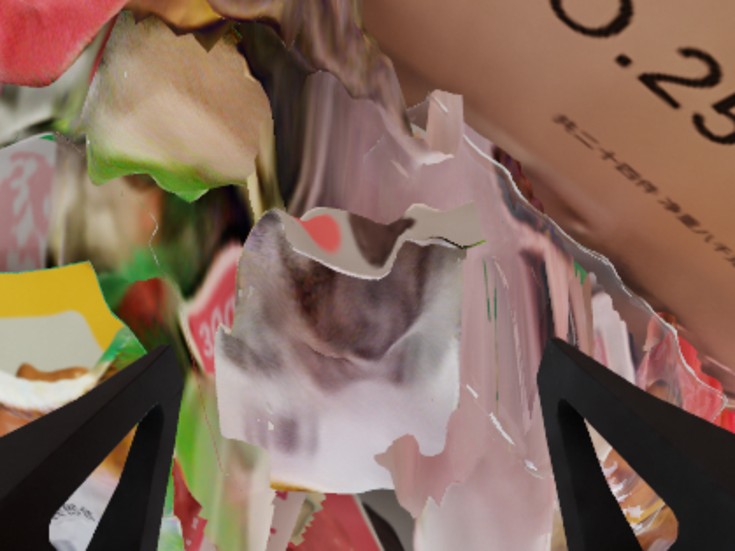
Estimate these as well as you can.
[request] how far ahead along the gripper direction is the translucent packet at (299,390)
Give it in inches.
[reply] 0.8in
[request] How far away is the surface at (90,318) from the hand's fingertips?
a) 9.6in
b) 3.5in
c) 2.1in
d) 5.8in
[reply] b
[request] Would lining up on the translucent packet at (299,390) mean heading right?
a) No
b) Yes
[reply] a
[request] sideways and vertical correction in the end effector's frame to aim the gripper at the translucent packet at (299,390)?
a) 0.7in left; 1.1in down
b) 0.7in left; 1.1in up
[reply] a
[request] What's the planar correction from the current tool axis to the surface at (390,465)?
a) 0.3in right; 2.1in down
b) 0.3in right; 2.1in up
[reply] a
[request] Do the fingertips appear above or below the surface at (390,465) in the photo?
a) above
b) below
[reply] a
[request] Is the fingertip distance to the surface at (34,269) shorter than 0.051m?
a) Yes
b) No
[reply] b
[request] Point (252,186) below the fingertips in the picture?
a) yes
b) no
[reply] b
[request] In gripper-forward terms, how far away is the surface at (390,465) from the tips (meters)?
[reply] 0.008m
